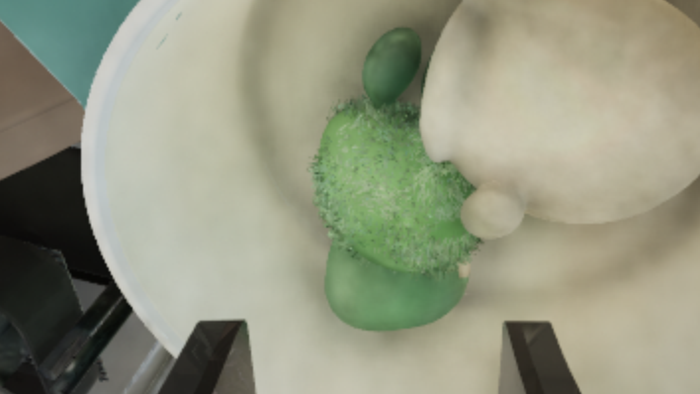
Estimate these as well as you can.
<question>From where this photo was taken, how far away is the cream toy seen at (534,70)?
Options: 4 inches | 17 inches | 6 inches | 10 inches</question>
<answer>4 inches</answer>
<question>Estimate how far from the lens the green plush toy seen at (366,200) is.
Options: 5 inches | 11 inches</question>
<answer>5 inches</answer>
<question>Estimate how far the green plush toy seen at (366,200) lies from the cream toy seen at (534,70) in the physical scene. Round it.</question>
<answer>2 inches.</answer>
